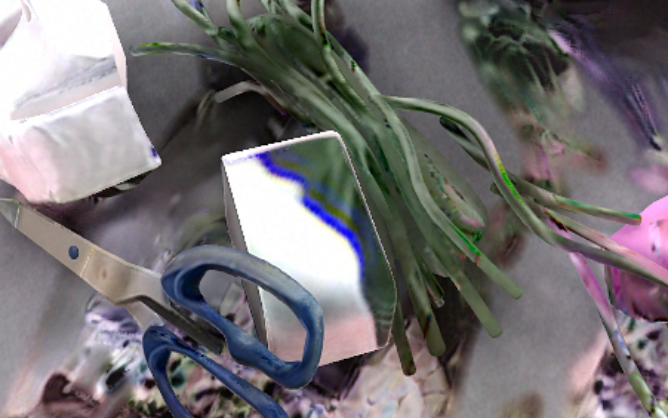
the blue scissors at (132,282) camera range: 38.1 cm.
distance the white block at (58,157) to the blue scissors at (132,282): 5.9 cm.
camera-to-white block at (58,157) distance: 38.4 cm.
